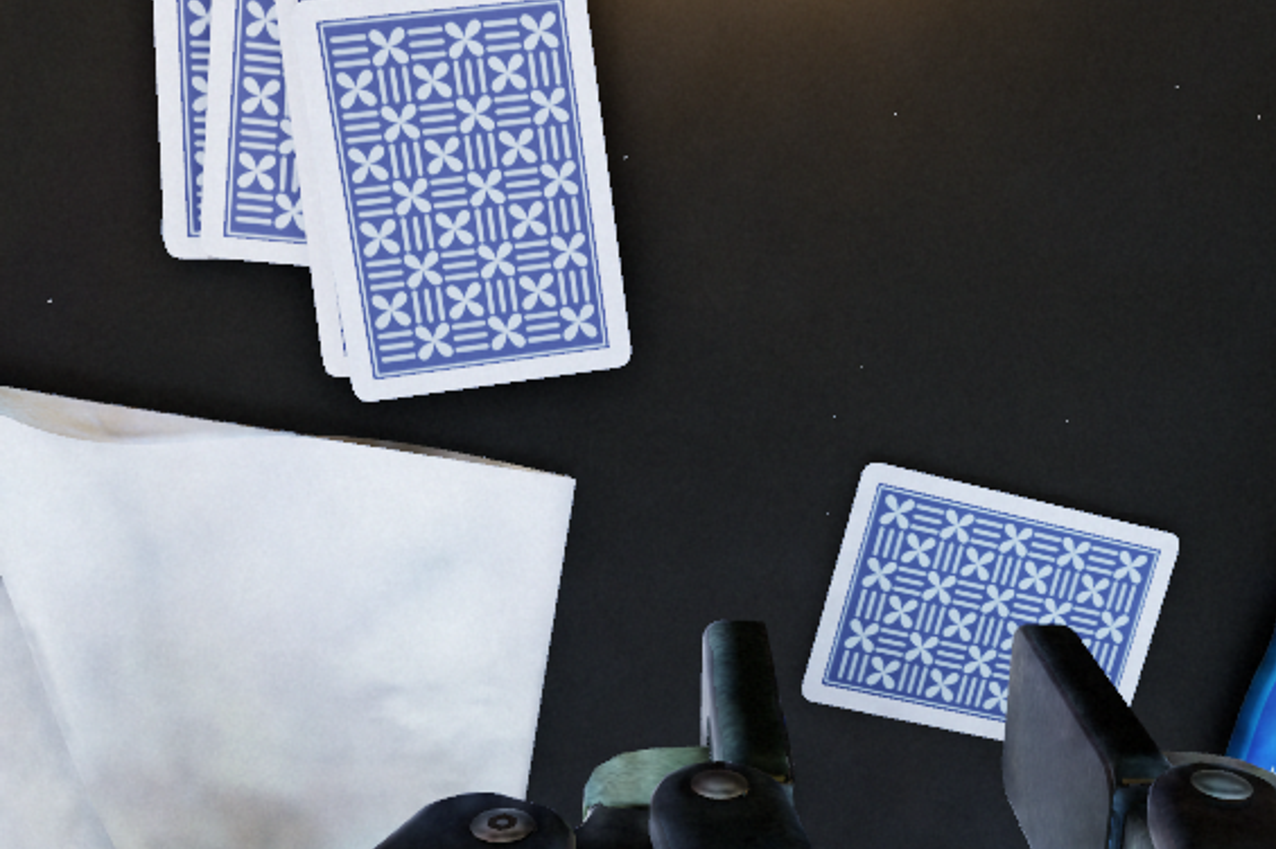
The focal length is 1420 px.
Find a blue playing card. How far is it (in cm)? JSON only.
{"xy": [911, 640], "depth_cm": 36.1}
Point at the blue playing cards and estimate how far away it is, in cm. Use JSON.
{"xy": [446, 82], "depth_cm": 31.2}
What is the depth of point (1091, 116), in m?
0.349
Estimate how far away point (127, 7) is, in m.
0.310
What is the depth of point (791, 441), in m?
0.350
